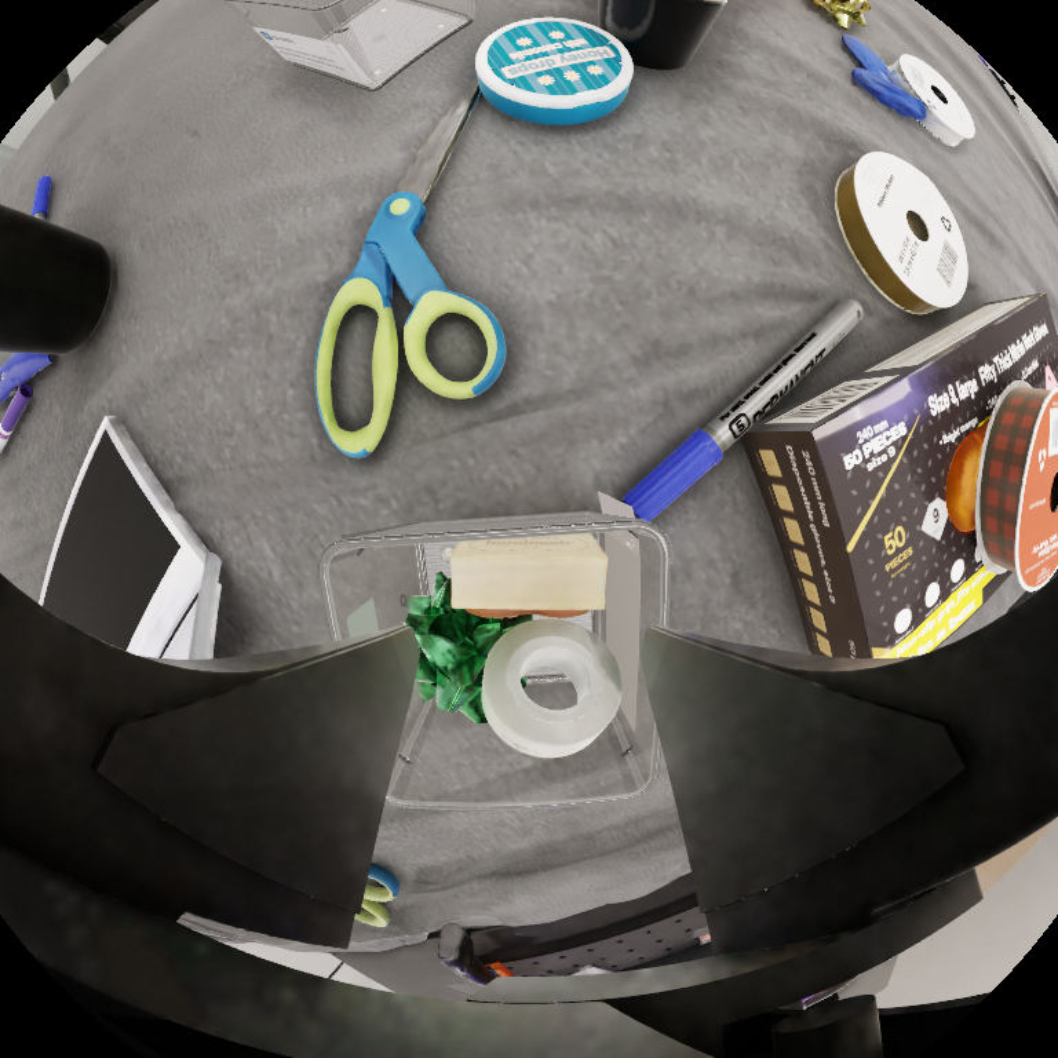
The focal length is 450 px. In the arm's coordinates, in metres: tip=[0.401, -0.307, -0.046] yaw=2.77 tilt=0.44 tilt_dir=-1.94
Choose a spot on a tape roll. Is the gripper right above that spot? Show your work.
Tape roll: at (583, 657)
Spot straight below the gripper: (530, 596)
Offset right in the image ≈ 0.021 m
Offset up in the image ≈ -0.031 m
Image right, in the arm's axes = (cos(yaw), sin(yaw)) = (cos(2.77), sin(2.77)) = (-0.932, 0.363)
Image up, in the arm's axes = (-sin(yaw), cos(yaw)) = (-0.363, -0.932)
Move = offset right × image right + offset up × image up = 0.021 × (-0.932, 0.363) + (-0.031) × (-0.363, -0.932) = (-0.008, 0.037) m
Target = tip + move = (0.401, -0.307) + (-0.008, 0.037) = (0.393, -0.270) m
Distance to move = √((-0.008)² + 0.037²) = 0.038 m
Lined up (within 0.02 m)? 0.038 ≥ 0.02, so no
